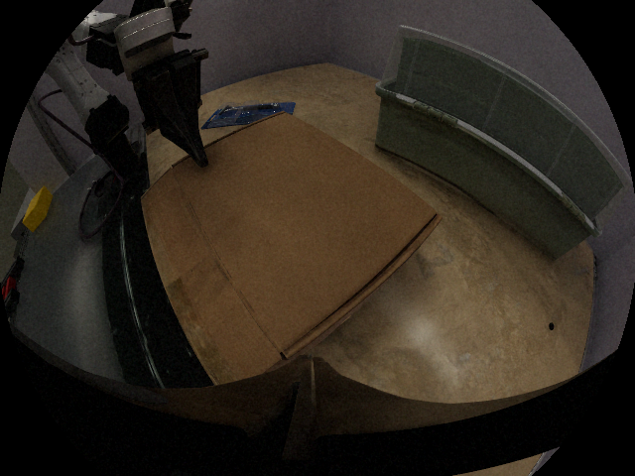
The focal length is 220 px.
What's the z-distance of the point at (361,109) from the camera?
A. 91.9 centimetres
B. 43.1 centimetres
B. 43.1 centimetres
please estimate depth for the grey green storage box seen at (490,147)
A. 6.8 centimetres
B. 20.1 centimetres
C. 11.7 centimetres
B. 20.1 centimetres
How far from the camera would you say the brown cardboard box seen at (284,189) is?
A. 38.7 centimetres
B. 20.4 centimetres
B. 20.4 centimetres
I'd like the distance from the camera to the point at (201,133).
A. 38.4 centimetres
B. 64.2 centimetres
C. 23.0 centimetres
A. 38.4 centimetres
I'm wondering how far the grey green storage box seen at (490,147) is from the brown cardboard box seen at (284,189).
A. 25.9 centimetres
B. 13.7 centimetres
A. 25.9 centimetres
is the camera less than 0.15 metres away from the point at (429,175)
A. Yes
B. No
B. No
